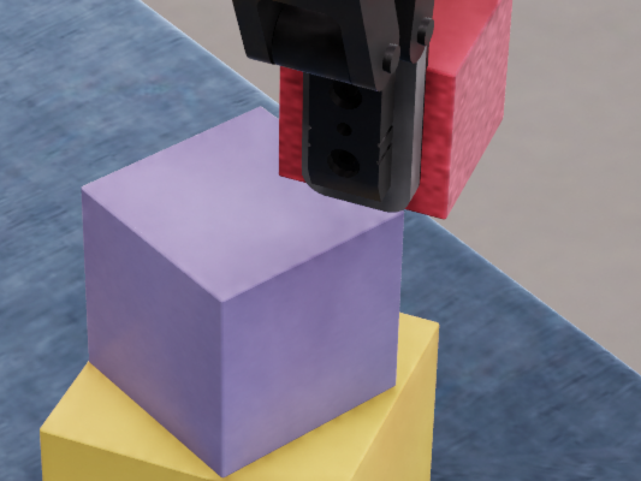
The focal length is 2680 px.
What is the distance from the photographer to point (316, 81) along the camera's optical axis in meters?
0.484

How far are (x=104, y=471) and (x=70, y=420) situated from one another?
0.045ft

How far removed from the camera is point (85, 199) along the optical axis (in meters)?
0.577

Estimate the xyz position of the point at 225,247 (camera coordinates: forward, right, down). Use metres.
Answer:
(0.561, -0.020, 0.001)

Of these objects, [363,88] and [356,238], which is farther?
[356,238]

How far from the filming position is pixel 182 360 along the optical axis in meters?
0.571

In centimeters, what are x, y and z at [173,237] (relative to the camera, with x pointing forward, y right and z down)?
(56.3, -3.1, -0.1)

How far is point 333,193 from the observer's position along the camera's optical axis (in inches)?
20.03

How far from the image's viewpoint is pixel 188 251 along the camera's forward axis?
56.0cm

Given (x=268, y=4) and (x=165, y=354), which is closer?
(x=268, y=4)

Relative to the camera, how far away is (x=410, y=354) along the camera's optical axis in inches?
24.11

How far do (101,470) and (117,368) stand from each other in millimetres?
23

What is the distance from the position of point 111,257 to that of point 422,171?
9.9 cm

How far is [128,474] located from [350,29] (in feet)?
0.574

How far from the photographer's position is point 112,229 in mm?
573

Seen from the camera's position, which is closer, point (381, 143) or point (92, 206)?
point (381, 143)

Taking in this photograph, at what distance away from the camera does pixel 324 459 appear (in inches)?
22.98
